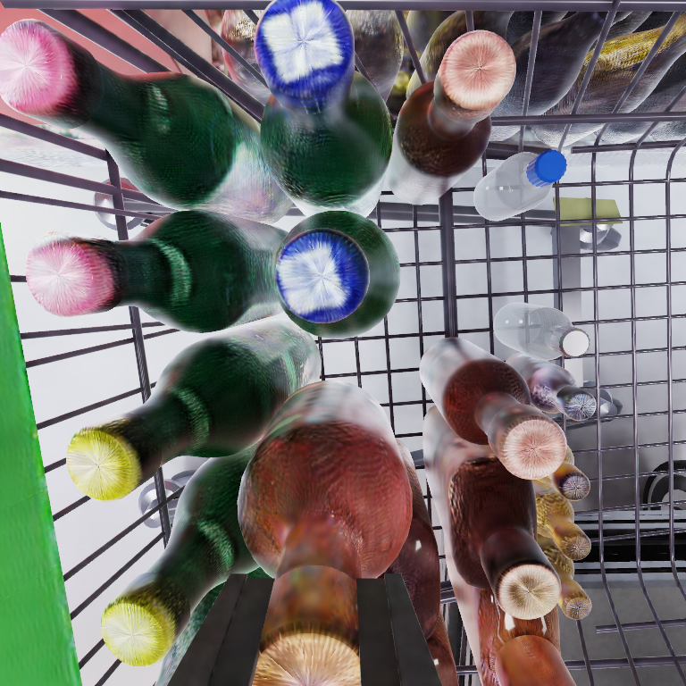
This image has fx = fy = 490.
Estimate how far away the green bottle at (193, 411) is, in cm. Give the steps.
True size ≈ 5.3 cm
Opposite edges: (172, 358), (212, 457)
Apparent size = sqrt((212 - 172)^2 + (457 - 358)^2) = 107 px
Depth = focal length * true size / apparent size = 490 * 5.3 / 107 = 24.3 cm
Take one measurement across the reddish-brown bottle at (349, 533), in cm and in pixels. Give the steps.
True size ≈ 6.3 cm
Opposite edges: (242, 533), (408, 533)
Apparent size = 408 - 242 = 166 px
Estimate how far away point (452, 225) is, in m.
0.349
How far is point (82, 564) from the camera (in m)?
0.234
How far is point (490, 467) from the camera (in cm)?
24.8
